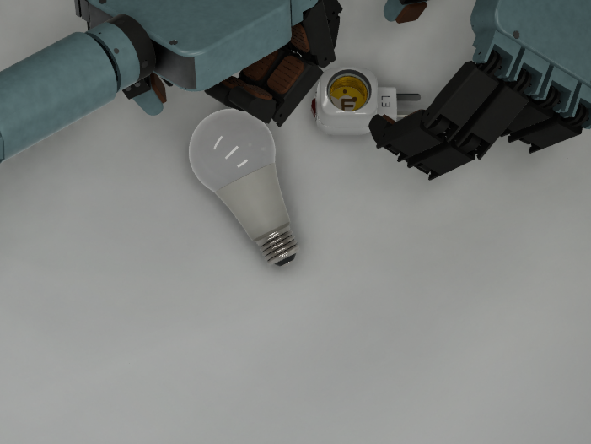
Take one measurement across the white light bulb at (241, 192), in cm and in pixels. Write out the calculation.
Real span ≈ 9.5 cm
Opposite edges: (221, 109), (253, 241)
Apparent span = √((253 - 221)² + (241 - 109)²) = 136 px
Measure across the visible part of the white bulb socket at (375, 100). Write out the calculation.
Real span ≈ 7.7 cm
Opposite edges: (311, 100), (417, 100)
Apparent span = 417 - 311 = 106 px
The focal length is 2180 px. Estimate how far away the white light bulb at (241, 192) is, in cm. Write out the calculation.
Depth = focal length · real span / apparent span = 2180 · 9.5 / 136 = 152.3 cm
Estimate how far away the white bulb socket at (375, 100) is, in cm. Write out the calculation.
Depth = focal length · real span / apparent span = 2180 · 7.7 / 106 = 158.4 cm
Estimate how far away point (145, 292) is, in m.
1.541
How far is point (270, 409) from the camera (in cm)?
151.2
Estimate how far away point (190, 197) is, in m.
1.565
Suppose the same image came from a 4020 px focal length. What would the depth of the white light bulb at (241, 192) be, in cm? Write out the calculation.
Depth = focal length · real span / apparent span = 4020 · 9.5 / 136 = 280.8 cm
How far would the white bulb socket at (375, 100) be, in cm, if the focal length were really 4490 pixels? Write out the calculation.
Depth = focal length · real span / apparent span = 4490 · 7.7 / 106 = 326.2 cm
